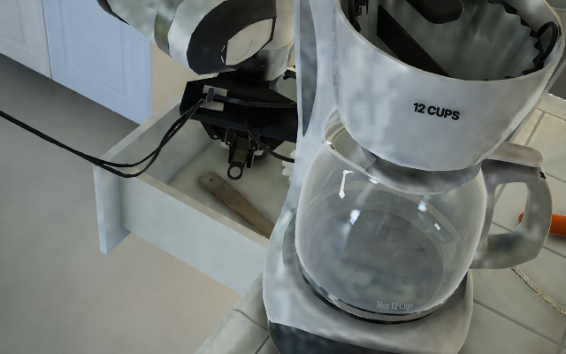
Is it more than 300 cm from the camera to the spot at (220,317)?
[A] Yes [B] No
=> B
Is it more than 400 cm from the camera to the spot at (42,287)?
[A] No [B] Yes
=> A
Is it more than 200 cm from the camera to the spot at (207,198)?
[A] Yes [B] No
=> B
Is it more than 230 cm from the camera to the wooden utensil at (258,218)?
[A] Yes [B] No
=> B
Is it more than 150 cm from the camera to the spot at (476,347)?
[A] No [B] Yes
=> A
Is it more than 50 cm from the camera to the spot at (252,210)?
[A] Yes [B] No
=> A
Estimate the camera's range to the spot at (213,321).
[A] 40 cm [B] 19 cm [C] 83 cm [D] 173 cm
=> D
